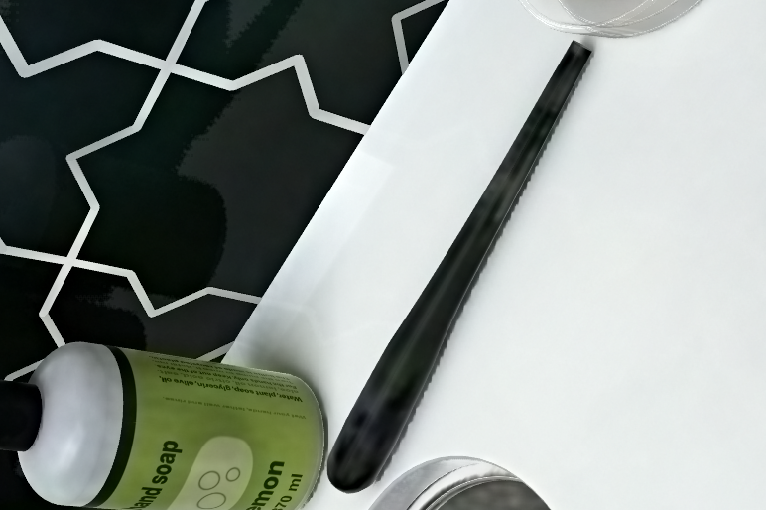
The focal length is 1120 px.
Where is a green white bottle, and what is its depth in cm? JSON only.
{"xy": [105, 441], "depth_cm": 43.9}
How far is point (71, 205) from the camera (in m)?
0.491
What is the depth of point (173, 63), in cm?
46.0
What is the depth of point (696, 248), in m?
0.358
